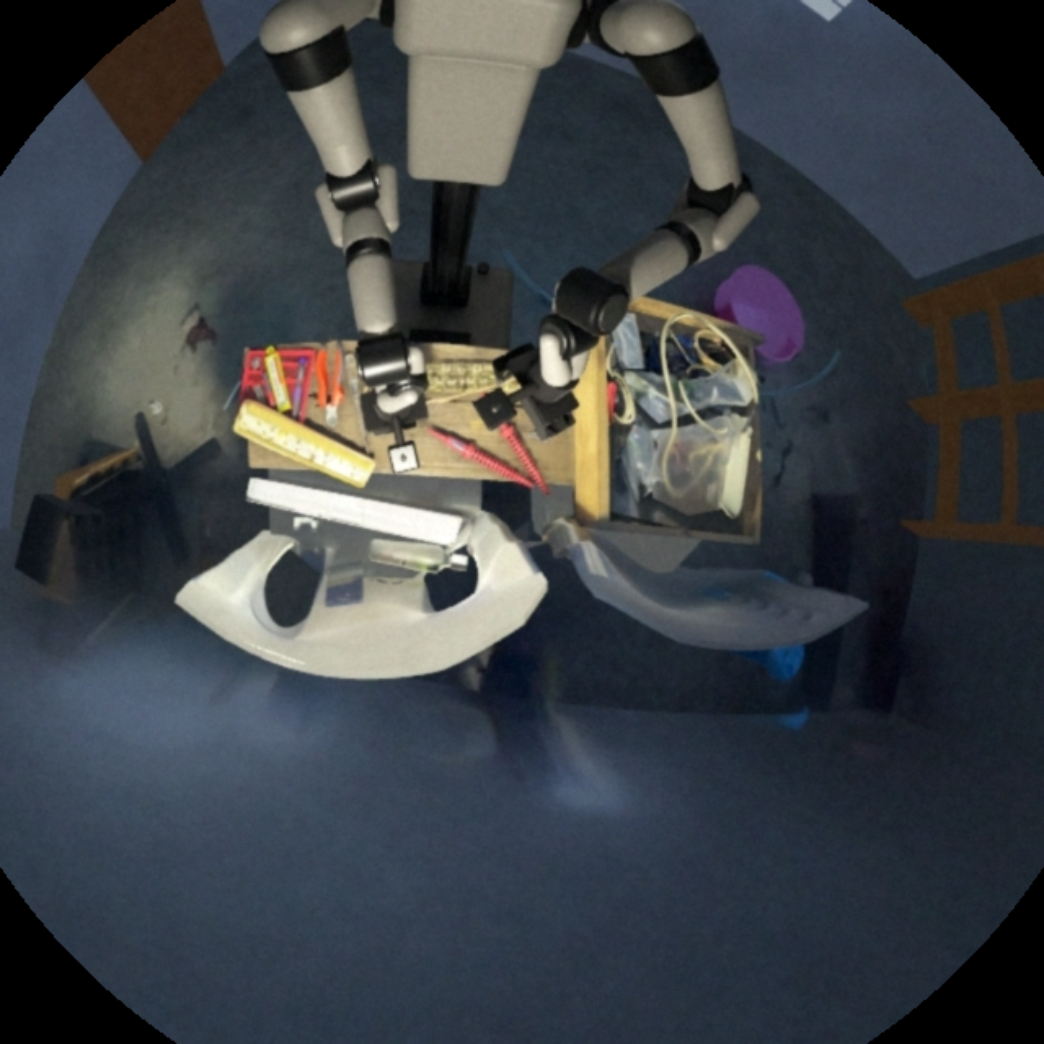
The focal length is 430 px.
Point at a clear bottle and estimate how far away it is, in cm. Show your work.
Location: (380, 553)
Opposite edges: (368, 549), (451, 561)
Span in the image = √((451 − 368)² + (561 − 549)²) = 84 px
Real span ≈ 16.1 cm
Depth = focal length × real span ÷ span in the image = 430 × 16.1 ÷ 84 = 82.4 cm
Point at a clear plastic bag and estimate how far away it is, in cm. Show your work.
Location: (633, 459)
Opposite edges: (633, 425), (648, 493)
Span in the image = √((648 − 633)² + (493 − 425)²) = 70 px
Real span ≈ 12.5 cm
Depth = focal length × real span ÷ span in the image = 430 × 12.5 ÷ 70 = 76.8 cm
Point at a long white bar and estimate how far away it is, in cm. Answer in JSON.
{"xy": [345, 506], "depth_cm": 77.5}
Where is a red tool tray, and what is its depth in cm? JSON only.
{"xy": [289, 361], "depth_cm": 70.6}
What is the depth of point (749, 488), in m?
0.829
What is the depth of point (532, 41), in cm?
25.7
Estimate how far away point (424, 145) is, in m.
0.463
